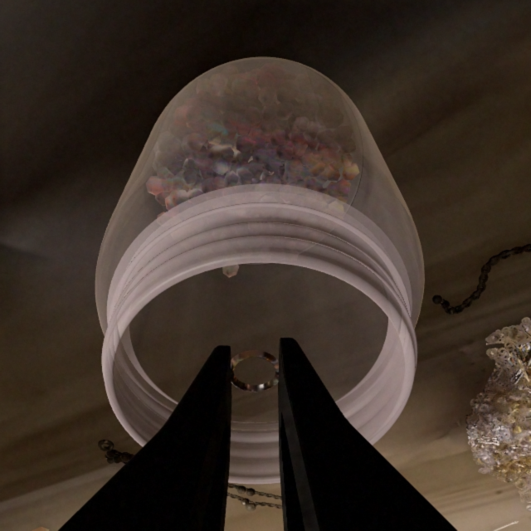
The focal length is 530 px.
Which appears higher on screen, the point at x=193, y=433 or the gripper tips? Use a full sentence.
In the image, the gripper tips appear higher than the point at x=193, y=433.
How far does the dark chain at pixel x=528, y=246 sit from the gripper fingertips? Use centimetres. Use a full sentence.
The distance separating the dark chain at pixel x=528, y=246 from the fingertips is 15.5 cm.
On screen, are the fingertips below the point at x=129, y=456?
No.
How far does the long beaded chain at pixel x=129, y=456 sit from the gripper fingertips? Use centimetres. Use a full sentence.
The distance separating the long beaded chain at pixel x=129, y=456 from the fingertips is 21.7 cm.
